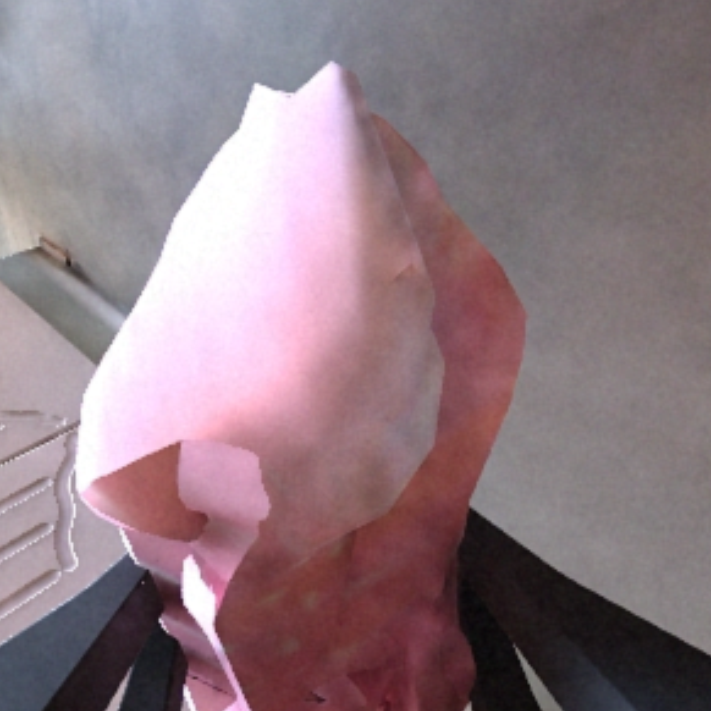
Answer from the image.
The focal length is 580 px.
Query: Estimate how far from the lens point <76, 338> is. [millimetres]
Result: 701 millimetres.
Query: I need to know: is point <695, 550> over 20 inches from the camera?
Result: No.
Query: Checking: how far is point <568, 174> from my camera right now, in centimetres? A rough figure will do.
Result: 35 centimetres.
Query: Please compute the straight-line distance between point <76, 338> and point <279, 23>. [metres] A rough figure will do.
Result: 0.45 metres.
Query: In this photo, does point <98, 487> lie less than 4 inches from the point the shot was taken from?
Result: Yes.
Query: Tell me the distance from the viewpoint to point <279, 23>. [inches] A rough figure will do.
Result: 17 inches.
